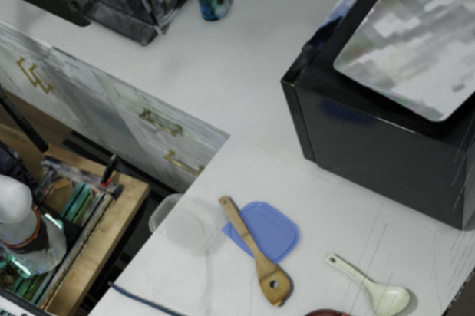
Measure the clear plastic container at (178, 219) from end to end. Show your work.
Physical size ≈ 15.1 cm
Edges: (158, 206), (211, 242)
Size in the image = sqrt((211 - 158)^2 + (242 - 206)^2) = 64 px
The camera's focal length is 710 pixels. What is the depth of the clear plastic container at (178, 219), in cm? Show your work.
Depth = focal length * physical size / size in the image = 710 * 15.1 / 64 = 167.5 cm
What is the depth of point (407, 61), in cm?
126.7
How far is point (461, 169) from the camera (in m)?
1.231
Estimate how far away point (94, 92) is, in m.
2.317
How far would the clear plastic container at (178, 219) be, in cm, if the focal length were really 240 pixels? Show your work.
Depth = focal length * physical size / size in the image = 240 * 15.1 / 64 = 56.6 cm
